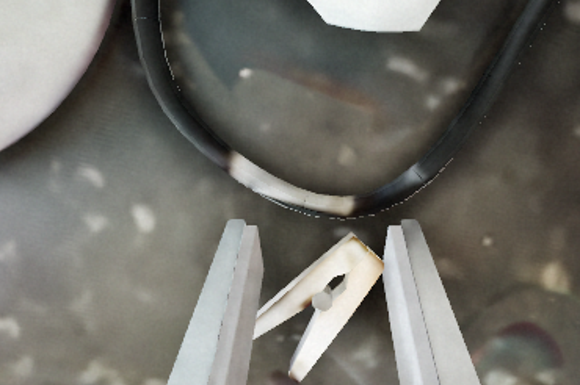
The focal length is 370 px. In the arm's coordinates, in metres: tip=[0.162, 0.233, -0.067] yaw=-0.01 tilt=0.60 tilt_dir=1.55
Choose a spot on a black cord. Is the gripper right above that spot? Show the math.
Black cord: at (508, 64)
Spot straight below the gripper: (322, 235)
Error right in the picture ≈ 0.052 m
Error up in the picture ≈ 0.050 m
Picture right, in the arm's axes = (cos(yaw), sin(yaw)) = (cos(-0.01), sin(-0.01)) = (1.000, -0.010)
Picture up, in the arm's axes = (-sin(yaw), cos(yaw)) = (0.010, 1.000)
Move = error right * picture right + error up * picture up = 0.052 * (1.000, -0.010) + 0.050 * (0.010, 1.000) = (0.052, 0.049) m
Goal = tip + move = (0.162, 0.233) + (0.052, 0.049) = (0.214, 0.282) m
Distance to move = sqrt(0.052^2 + 0.049^2) = 0.071 m
Lined up (within 0.02 m)? 0.071 >= 0.02, so no
